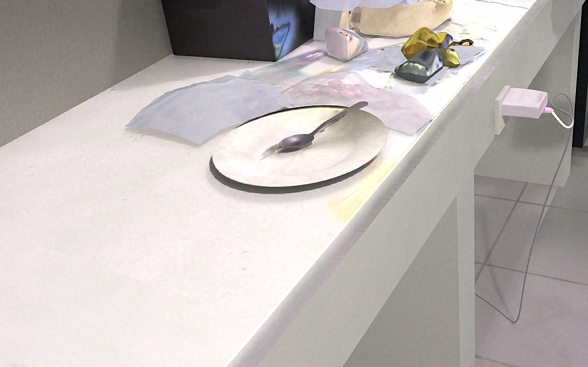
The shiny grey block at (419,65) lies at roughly 119 cm from the camera.
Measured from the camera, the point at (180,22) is 147 cm away.
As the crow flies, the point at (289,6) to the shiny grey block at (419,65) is 35 cm.
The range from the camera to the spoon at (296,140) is 104 cm.
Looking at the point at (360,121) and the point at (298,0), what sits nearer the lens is the point at (360,121).
